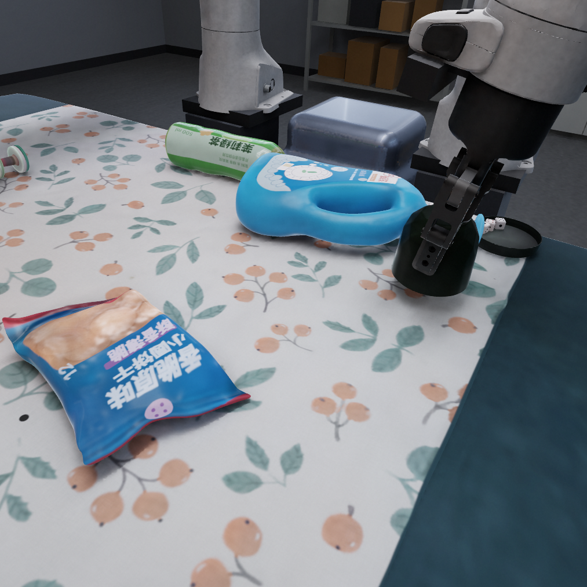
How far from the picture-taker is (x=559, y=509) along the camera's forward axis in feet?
1.044

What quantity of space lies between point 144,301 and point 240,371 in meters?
0.109

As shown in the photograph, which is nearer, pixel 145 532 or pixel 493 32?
pixel 145 532

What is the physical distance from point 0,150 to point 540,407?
0.844 meters

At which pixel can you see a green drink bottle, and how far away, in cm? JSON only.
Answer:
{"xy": [188, 145], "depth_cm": 70.8}

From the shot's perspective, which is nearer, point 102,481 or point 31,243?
point 102,481

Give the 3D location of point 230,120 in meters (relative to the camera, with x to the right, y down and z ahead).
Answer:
(-0.124, -0.343, 0.949)

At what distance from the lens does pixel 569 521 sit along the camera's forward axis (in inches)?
12.27

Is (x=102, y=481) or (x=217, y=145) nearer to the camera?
(x=102, y=481)

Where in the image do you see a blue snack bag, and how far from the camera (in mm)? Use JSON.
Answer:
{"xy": [153, 363], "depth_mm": 366}

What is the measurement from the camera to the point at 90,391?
34.9cm

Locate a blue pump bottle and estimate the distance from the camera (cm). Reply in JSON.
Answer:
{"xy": [304, 193], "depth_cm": 55.4}

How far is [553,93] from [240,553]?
363 mm

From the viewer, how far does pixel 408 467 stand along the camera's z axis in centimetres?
33.8

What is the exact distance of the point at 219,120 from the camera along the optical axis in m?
0.963

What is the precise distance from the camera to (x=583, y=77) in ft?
1.078

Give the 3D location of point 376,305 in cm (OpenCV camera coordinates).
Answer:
(8.5, 1.2, 49.0)

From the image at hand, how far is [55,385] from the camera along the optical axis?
14.07 inches

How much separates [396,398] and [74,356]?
0.258 m

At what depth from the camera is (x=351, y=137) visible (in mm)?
874
